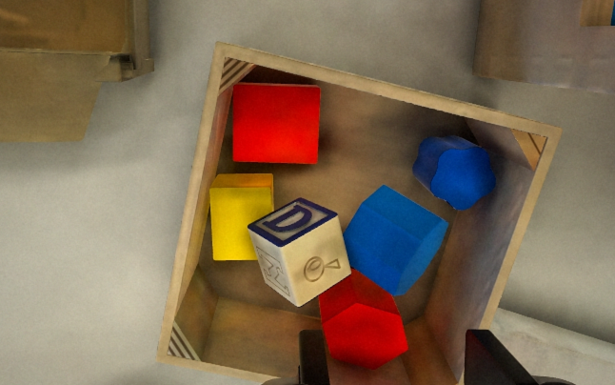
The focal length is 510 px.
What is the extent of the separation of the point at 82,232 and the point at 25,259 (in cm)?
3.5

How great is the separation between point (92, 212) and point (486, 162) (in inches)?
7.49

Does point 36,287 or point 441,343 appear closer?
point 441,343

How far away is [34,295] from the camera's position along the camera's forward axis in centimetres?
26.5

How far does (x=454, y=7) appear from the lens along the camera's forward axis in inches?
9.25

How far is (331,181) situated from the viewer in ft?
0.82

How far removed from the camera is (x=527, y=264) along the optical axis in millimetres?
271

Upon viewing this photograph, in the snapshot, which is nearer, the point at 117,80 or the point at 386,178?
the point at 117,80

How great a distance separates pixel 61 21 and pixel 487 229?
7.44 inches

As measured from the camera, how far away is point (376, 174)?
25.1 centimetres

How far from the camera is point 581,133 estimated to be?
253mm

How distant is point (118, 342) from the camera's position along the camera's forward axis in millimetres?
274

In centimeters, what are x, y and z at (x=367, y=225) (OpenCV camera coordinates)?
(2.5, 1.3, 20.7)

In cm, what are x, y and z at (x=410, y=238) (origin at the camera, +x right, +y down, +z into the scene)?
(4.0, 1.8, 19.9)

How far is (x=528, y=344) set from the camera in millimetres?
251

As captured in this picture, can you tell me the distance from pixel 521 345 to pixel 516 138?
0.12 meters
